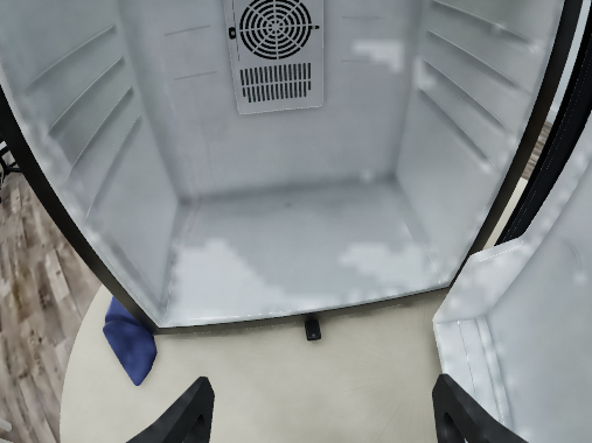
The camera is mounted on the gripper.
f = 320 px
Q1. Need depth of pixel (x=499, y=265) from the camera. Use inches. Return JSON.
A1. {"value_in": 8.8}

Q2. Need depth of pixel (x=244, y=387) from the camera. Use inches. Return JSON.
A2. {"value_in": 13.3}

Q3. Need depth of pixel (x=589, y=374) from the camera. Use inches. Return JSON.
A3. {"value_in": 5.1}

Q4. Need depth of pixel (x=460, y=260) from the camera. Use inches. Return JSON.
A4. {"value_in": 12.9}

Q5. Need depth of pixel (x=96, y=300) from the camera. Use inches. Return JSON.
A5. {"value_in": 17.0}

